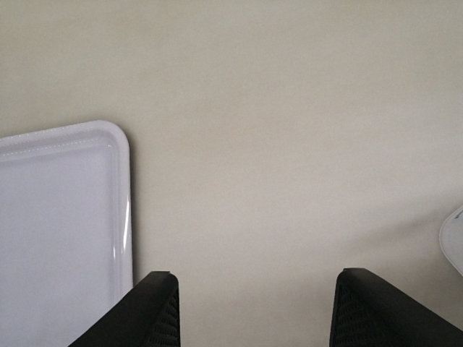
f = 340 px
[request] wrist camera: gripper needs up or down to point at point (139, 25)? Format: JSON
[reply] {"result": "up"}
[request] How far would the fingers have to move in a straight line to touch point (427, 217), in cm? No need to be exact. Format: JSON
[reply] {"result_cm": 20}
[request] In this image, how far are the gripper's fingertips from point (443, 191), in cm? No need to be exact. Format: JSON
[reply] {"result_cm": 21}
